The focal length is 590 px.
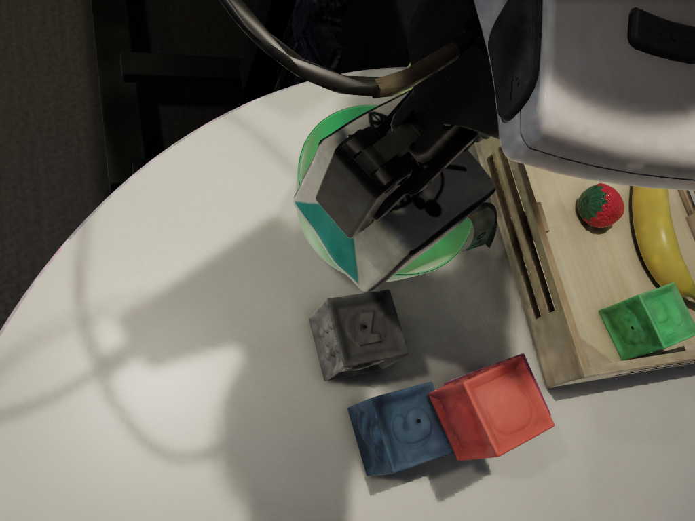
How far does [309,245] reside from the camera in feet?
1.701

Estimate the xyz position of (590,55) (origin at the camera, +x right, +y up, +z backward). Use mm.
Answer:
(59, 49, -142)

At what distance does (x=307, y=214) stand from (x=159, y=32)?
127.1cm

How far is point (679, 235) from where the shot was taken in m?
0.684

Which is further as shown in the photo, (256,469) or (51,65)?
(51,65)

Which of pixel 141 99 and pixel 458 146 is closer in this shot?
pixel 458 146

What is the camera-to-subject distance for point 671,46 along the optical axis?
0.145 m

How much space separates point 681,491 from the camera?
55.9 cm

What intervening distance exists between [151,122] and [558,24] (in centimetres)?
132.3

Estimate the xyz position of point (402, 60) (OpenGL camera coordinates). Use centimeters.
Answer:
(15.7, 57.4, -168.9)

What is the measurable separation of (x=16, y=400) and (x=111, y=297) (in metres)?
0.093

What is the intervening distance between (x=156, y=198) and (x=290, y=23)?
1.256 feet

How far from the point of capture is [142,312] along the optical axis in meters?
0.448

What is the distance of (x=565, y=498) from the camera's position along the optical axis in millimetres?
513

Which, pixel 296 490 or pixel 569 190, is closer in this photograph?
pixel 296 490

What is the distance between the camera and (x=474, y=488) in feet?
1.601

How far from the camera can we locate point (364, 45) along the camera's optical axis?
1.659m
